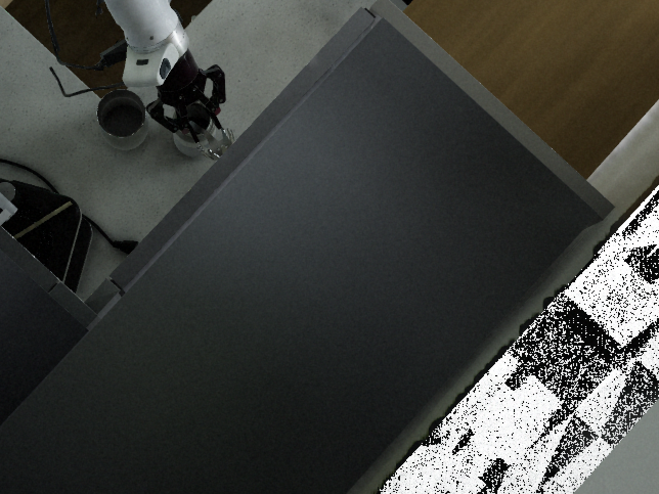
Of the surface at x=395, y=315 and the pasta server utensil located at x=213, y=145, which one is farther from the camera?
It would be the pasta server utensil located at x=213, y=145.
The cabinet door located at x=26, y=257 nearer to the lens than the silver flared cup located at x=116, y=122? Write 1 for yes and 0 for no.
1
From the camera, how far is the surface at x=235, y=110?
The depth is 330cm.
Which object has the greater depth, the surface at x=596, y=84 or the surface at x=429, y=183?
It would be the surface at x=596, y=84.
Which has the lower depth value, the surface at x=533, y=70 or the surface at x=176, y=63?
That would be the surface at x=533, y=70.
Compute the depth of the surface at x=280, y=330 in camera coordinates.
186cm.
